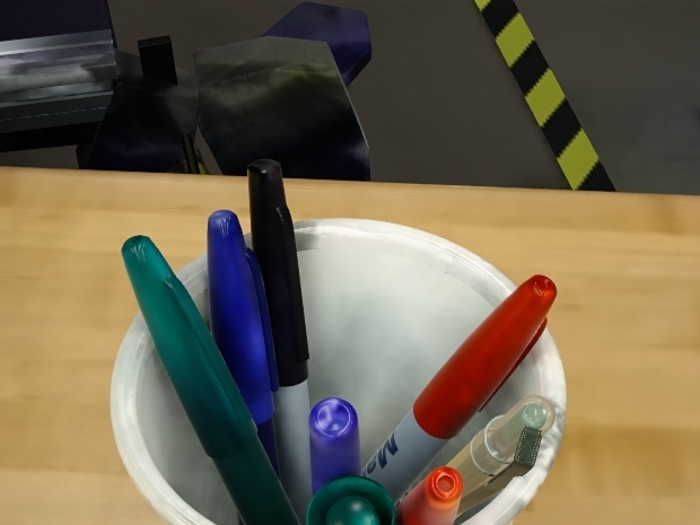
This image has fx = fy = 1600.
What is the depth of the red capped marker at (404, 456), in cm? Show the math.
Physical size ≈ 1.1 cm
Endpoints: (385, 440), (423, 472)
Apparent size = √((423 − 385)² + (472 − 440)²) = 50 px
Depth = focal length × physical size ÷ apparent size = 1600 × 1.1 ÷ 50 = 35.2 cm
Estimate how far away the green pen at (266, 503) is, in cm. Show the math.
Physical size ≈ 1.1 cm
Endpoints: (240, 517), (286, 494)
Apparent size = √((286 − 240)² + (517 − 494)²) = 51 px
Depth = focal length × physical size ÷ apparent size = 1600 × 1.1 ÷ 51 = 34.5 cm
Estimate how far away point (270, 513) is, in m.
0.350
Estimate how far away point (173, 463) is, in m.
0.352
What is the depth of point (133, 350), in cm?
32.5
